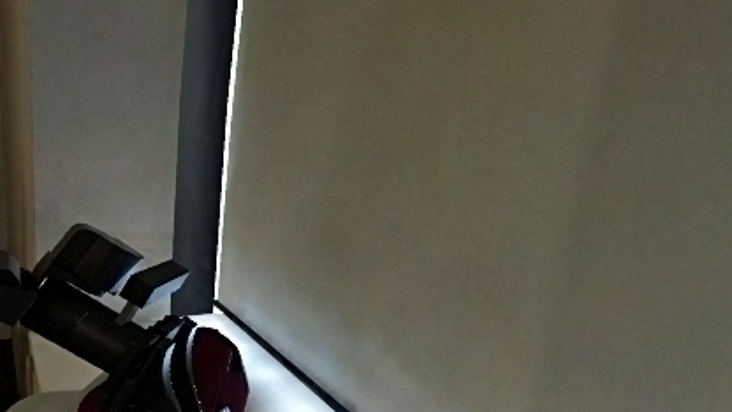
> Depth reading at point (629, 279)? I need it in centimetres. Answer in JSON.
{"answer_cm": 40.2}
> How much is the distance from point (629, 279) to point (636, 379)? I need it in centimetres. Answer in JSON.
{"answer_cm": 9.6}
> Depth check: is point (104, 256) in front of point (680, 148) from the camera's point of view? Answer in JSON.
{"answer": false}
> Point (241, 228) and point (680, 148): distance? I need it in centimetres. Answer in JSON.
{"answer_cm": 93.2}
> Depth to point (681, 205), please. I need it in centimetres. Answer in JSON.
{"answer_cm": 37.7}
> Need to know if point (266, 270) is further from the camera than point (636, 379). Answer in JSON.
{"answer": true}
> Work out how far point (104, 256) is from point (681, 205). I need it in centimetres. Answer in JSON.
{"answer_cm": 56.2}
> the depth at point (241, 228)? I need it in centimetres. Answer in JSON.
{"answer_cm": 111.3}
